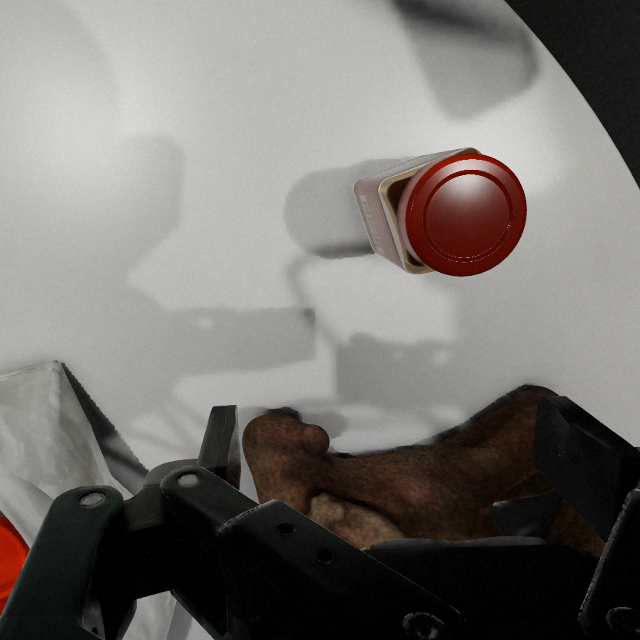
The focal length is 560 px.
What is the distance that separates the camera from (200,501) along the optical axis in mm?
103

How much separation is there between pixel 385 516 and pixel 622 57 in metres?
1.021

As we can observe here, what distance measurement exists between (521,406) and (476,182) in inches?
6.64

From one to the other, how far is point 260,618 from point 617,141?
115.3 cm

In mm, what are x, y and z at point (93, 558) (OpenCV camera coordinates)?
(-38, 40, 88)

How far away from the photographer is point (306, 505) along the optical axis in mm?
291

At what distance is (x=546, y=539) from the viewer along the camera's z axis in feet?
1.075

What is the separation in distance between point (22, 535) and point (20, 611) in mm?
229

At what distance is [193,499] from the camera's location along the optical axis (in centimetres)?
10.4

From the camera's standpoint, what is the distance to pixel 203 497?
0.344 feet

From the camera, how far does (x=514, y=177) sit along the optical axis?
20.7cm

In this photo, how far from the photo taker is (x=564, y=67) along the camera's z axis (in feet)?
3.320

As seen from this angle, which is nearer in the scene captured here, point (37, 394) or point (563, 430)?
point (563, 430)

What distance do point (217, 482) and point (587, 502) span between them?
0.295ft

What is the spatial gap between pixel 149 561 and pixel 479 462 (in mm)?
243

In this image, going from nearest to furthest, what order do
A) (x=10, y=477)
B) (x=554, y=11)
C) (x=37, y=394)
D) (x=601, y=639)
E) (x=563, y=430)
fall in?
(x=601, y=639), (x=563, y=430), (x=10, y=477), (x=37, y=394), (x=554, y=11)

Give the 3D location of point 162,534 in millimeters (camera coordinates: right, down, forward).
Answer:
(-31, 42, 105)

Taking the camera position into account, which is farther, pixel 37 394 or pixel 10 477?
pixel 37 394

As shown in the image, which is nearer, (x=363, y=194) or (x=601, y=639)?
(x=601, y=639)

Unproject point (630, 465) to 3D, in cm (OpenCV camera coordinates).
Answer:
(6.6, 3.2, 12.8)

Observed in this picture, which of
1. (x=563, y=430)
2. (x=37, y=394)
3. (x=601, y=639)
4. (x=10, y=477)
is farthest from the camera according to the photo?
(x=37, y=394)

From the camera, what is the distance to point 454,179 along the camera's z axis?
8.09 inches

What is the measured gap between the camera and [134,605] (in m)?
0.109
